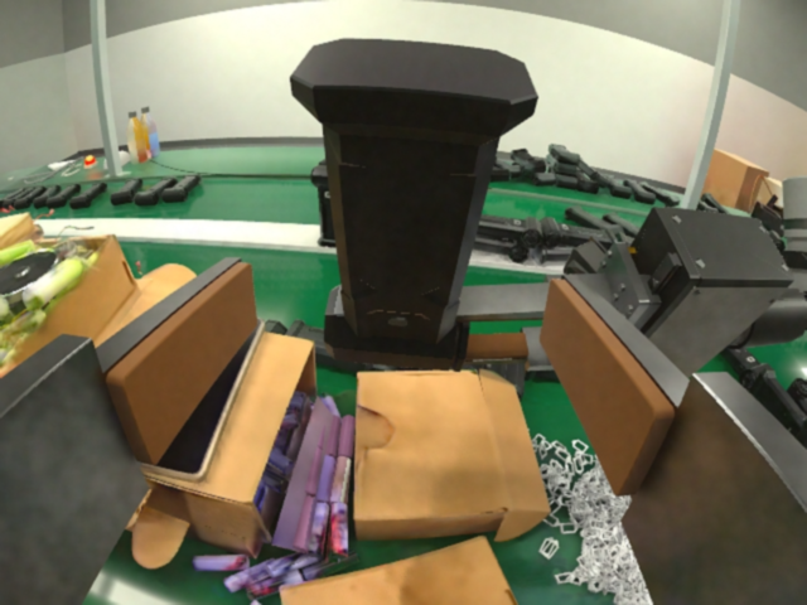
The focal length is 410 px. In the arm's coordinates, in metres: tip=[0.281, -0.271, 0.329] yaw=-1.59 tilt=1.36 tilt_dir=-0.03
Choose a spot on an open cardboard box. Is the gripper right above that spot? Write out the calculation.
Open cardboard box: at (267, 377)
Going straight down, the gripper lands at: (382, 602)
Offset right in the image ≈ -0.105 m
Offset up in the image ≈ 0.146 m
Image right, in the arm's axes = (cos(yaw), sin(yaw)) = (cos(-1.59), sin(-1.59)) = (-0.019, -1.000)
Image up, in the arm's axes = (-sin(yaw), cos(yaw)) = (1.000, -0.019)
Move = offset right × image right + offset up × image up = -0.105 × (-0.019, -1.000) + 0.146 × (1.000, -0.019) = (0.148, 0.102) m
Goal = tip + move = (0.281, -0.271) + (0.148, 0.102) = (0.429, -0.169) m
Distance to move = √(0.148² + 0.102²) = 0.180 m
Lined up (within 0.02 m)? 0.180 ≥ 0.02, so no
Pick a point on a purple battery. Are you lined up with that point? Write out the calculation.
Purple battery: at (230, 565)
Going straight down, the gripper lands at: (382, 602)
Offset right in the image ≈ -0.131 m
Offset up in the image ≈ 0.020 m
Image right, in the arm's axes = (cos(yaw), sin(yaw)) = (cos(-1.59), sin(-1.59)) = (-0.019, -1.000)
Image up, in the arm's axes = (-sin(yaw), cos(yaw)) = (1.000, -0.019)
Move = offset right × image right + offset up × image up = -0.131 × (-0.019, -1.000) + 0.020 × (1.000, -0.019) = (0.022, 0.131) m
Goal = tip + move = (0.281, -0.271) + (0.022, 0.131) = (0.303, -0.140) m
Distance to move = √(0.022² + 0.131²) = 0.133 m
Lined up (within 0.02 m)? 0.133 ≥ 0.02, so no
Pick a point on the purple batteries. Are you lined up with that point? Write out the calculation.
Purple batteries: at (330, 490)
Going straight down, the gripper lands at: (382, 602)
Offset right in the image ≈ -0.053 m
Offset up in the image ≈ 0.102 m
Image right, in the arm's axes = (cos(yaw), sin(yaw)) = (cos(-1.59), sin(-1.59)) = (-0.019, -1.000)
Image up, in the arm's axes = (-sin(yaw), cos(yaw)) = (1.000, -0.019)
Move = offset right × image right + offset up × image up = -0.053 × (-0.019, -1.000) + 0.102 × (1.000, -0.019) = (0.103, 0.051) m
Goal = tip + move = (0.281, -0.271) + (0.103, 0.051) = (0.384, -0.220) m
Distance to move = √(0.103² + 0.051²) = 0.115 m
Lined up (within 0.02 m)? 0.115 ≥ 0.02, so no
